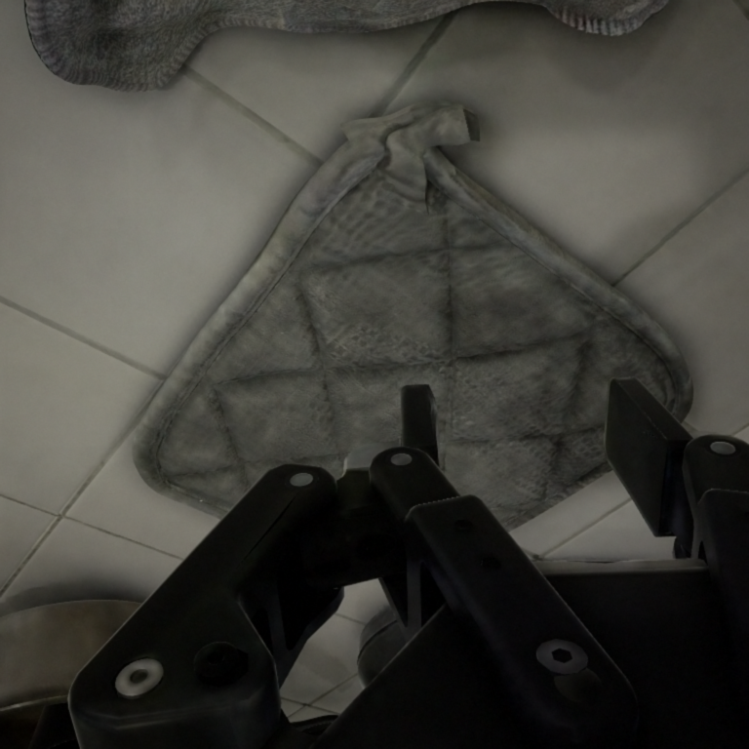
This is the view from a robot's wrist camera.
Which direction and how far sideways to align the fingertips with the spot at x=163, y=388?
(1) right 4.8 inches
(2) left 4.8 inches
2
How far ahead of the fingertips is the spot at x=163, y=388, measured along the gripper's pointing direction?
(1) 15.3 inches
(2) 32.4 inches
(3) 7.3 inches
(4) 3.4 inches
4
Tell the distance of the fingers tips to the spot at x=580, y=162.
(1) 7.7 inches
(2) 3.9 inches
2
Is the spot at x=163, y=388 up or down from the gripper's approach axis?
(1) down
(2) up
1
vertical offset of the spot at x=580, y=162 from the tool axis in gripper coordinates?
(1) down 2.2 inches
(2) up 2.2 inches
2
